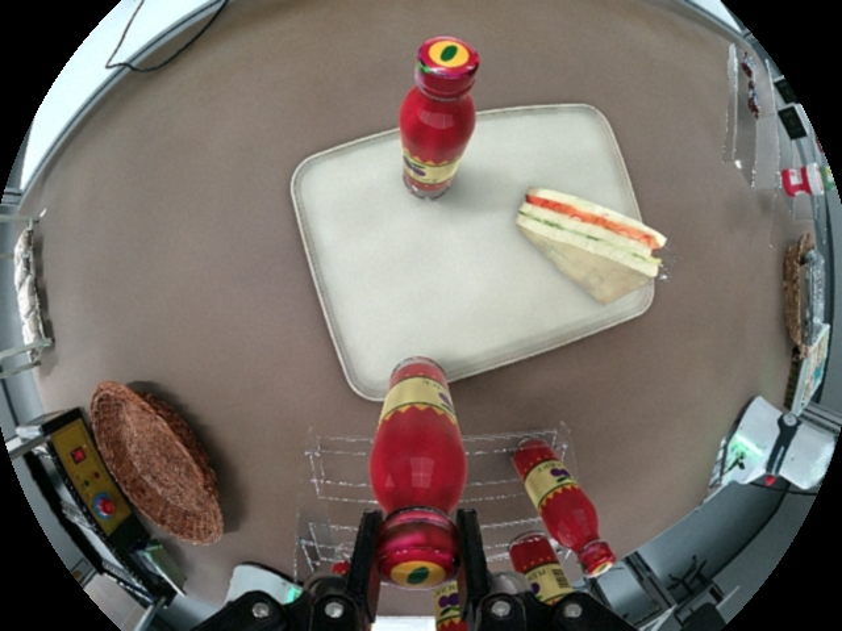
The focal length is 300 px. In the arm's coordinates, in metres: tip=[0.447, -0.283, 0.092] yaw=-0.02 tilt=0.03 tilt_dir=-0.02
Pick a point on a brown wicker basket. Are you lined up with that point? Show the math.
Brown wicker basket: pixel (176, 438)
Going straight down, the gripper lands at: (414, 399)
Error right in the image ≈ -0.287 m
Error up in the image ≈ -0.092 m
Image right, in the arm's axes = (cos(yaw), sin(yaw)) = (cos(-0.02), sin(-0.02)) = (1.000, -0.020)
Image up, in the arm's axes = (-sin(yaw), cos(yaw)) = (0.020, 1.000)
Move = error right · image right + error up · image up = -0.287 · (1.000, -0.020) + (-0.092) · (0.020, 1.000) = (-0.289, -0.086) m
Target = tip + move = (0.447, -0.283) + (-0.289, -0.086) = (0.158, -0.369) m
Length of the move = √((-0.289)² + (-0.086)²) = 0.302 m
Lined up (within 0.02 m)? 0.302 ≥ 0.02, so no
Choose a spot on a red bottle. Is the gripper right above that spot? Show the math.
Red bottle: pixel (567, 502)
Going straight down, the gripper lands at: (414, 399)
Error right in the image ≈ 0.132 m
Error up in the image ≈ -0.098 m
Image right, in the arm's axes = (cos(yaw), sin(yaw)) = (cos(-0.02), sin(-0.02)) = (1.000, -0.020)
Image up, in the arm's axes = (-sin(yaw), cos(yaw)) = (0.020, 1.000)
Move = error right · image right + error up · image up = 0.132 · (1.000, -0.020) + (-0.098) · (0.020, 1.000) = (0.130, -0.101) m
Target = tip + move = (0.447, -0.283) + (0.130, -0.101) = (0.577, -0.384) m
Length of the move = √(0.130² + (-0.101)²) = 0.165 m
Lined up (within 0.02 m)? 0.165 ≥ 0.02, so no
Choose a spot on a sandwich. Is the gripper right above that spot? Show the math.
Sandwich: pixel (567, 224)
Going straight down, the gripper lands at: (414, 399)
Error right in the image ≈ 0.140 m
Error up in the image ≈ 0.140 m
Image right, in the arm's axes = (cos(yaw), sin(yaw)) = (cos(-0.02), sin(-0.02)) = (1.000, -0.020)
Image up, in the arm's axes = (-sin(yaw), cos(yaw)) = (0.020, 1.000)
Move = error right · image right + error up · image up = 0.140 · (1.000, -0.020) + 0.140 · (0.020, 1.000) = (0.143, 0.137) m
Target = tip + move = (0.447, -0.283) + (0.143, 0.137) = (0.590, -0.146) m
Length of the move = √(0.143² + 0.137²) = 0.198 m
Lined up (within 0.02 m)? 0.198 ≥ 0.02, so no
